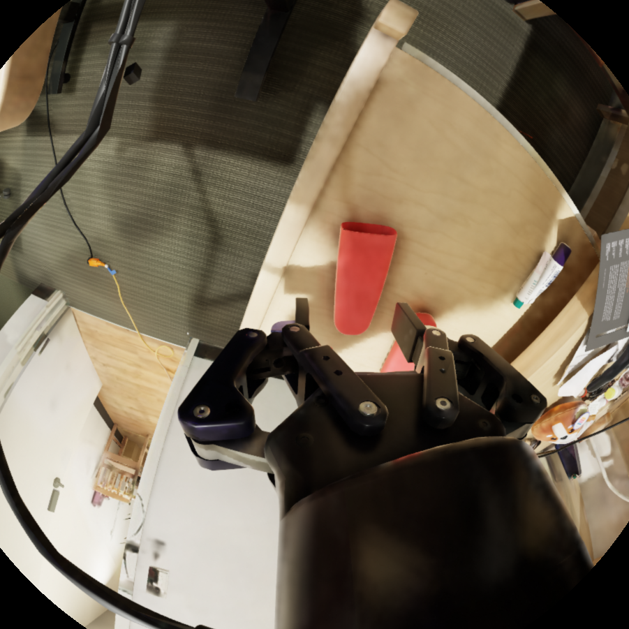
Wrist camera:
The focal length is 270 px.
the red case at x=364, y=246 depth from viewpoint	7.2 inches
camera range to the dark blue case at x=571, y=452	15.7 inches
additional distance the spot at pixel x=39, y=451 beyond the white tube at x=524, y=292	23.4 inches
the spot at pixel x=294, y=145 farther than the black glove at x=595, y=386 by	20.4 inches
depth excess of the spot at pixel x=377, y=438 over the spot at pixel x=539, y=477	1.6 inches
farthest of the spot at pixel x=556, y=217 and the spot at pixel x=82, y=169	The spot at pixel x=82, y=169
depth reading for the spot at pixel x=472, y=68	19.0 inches
